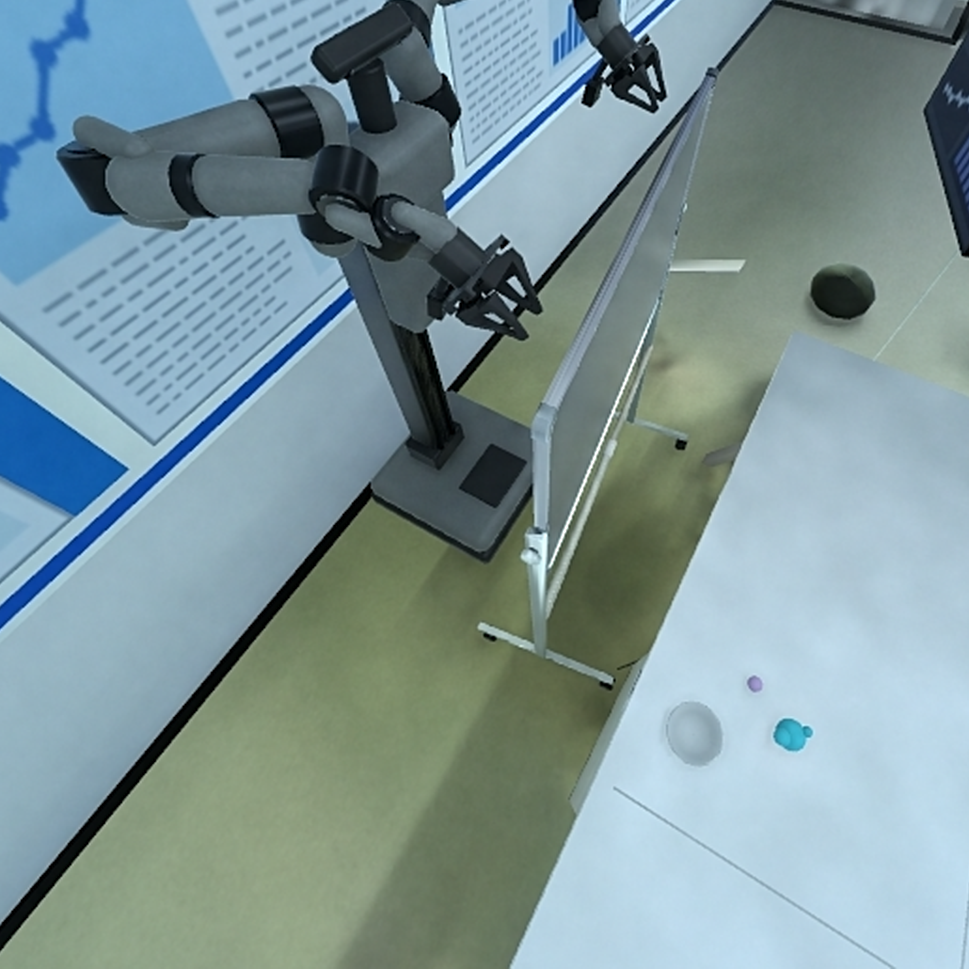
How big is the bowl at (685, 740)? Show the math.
Physical size ≈ 9.6 cm
Edge pixels: (675, 753), (714, 714)
Apparent size = √((714 - 675)² + (753 - 714)²) = 55 px
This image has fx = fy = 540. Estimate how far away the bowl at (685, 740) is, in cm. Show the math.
Distance = focal length × physical size / apparent size = 540 × 9.6 / 55 = 94.3 cm
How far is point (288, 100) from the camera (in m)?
0.712
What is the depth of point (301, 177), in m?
0.555
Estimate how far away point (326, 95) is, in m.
0.744
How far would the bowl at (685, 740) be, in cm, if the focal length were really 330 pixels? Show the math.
Distance = focal length × physical size / apparent size = 330 × 9.6 / 55 = 57.6 cm
